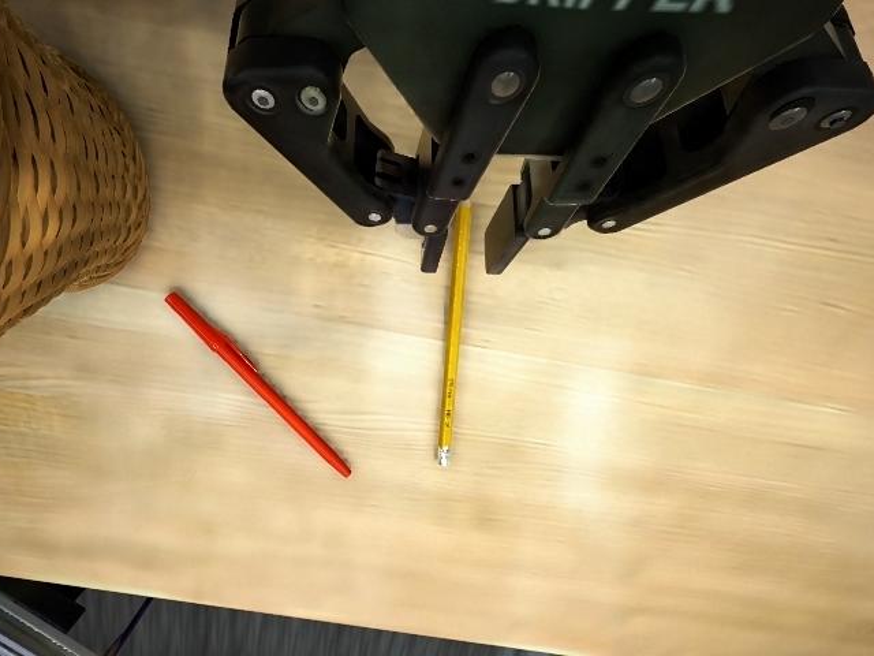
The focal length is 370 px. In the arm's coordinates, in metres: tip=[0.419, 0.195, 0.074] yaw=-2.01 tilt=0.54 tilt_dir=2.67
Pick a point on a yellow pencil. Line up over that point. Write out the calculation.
Yellow pencil: at (463, 208)
Going straight down, the gripper lands at: (447, 250)
Gap right in the picture ≈ 0.005 m
Gap up in the picture ≈ 0.021 m
Picture right, in the arm's axes = (cos(yaw), sin(yaw)) = (cos(-2.01), sin(-2.01)) = (-0.425, -0.905)
Picture up, in the arm's axes = (-sin(yaw), cos(yaw)) = (0.905, -0.425)
Move = gap right * picture right + gap up * picture up = 0.005 * (-0.425, -0.905) + 0.021 * (0.905, -0.425) = (0.017, -0.013) m
New position = tip + move = (0.419, 0.195) + (0.017, -0.013) = (0.436, 0.182) m
Distance to move = sqrt(0.017^2 + (-0.013)^2) = 0.021 m
Already lined up (within 0.02 m)? 0.021 >= 0.02, so no
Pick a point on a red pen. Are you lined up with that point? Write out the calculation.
Red pen: at (302, 427)
Going straight down, the gripper lands at: (447, 250)
Gap right in the picture ≈ -0.082 m
Gap up in the picture ≈ -0.109 m
Picture right, in the arm's axes = (cos(yaw), sin(yaw)) = (cos(-2.01), sin(-2.01)) = (-0.425, -0.905)
Picture up, in the arm's axes = (-sin(yaw), cos(yaw)) = (0.905, -0.425)
Move = gap right * picture right + gap up * picture up = -0.082 * (-0.425, -0.905) + (-0.109) * (0.905, -0.425) = (-0.064, 0.121) m
New position = tip + move = (0.419, 0.195) + (-0.064, 0.121) = (0.355, 0.316) m
Distance to move = sqrt((-0.064)^2 + 0.121^2) = 0.137 m
Lined up (within 0.02 m)? 0.137 >= 0.02, so no
